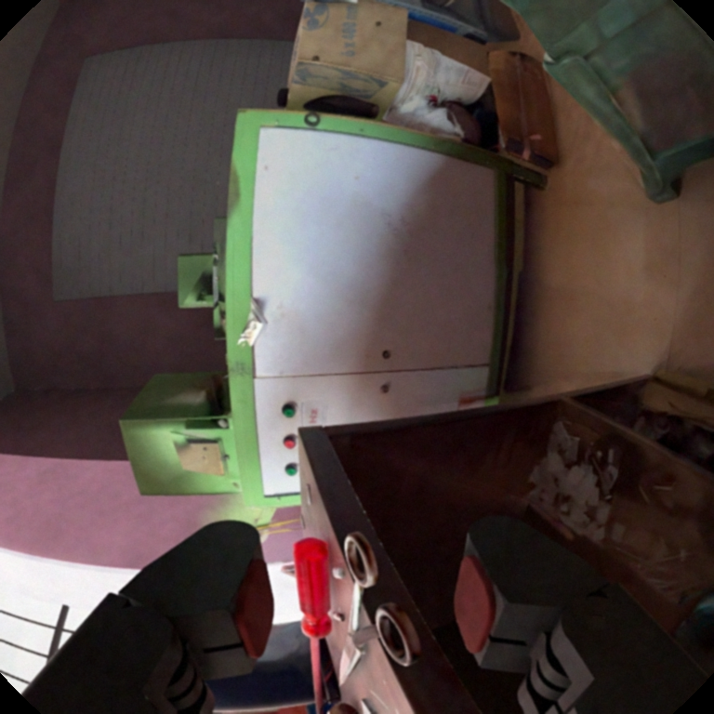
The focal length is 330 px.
[request] Depth of point (432, 56) from the viewer? [inches] Just the number.
[reply] 23.1
[request] How much distance separates the camera from the red screwdriver at (315, 583)? [inches] Just the number.
[reply] 7.0
[request] quick check: the brown package at (522, 142) or the silver scissors at (412, 654) closer to cam?
[reply] silver scissors
[request] Work out how far point (509, 682) is from the camera's viewpoint. [inches] Just the number.
[reply] 13.1
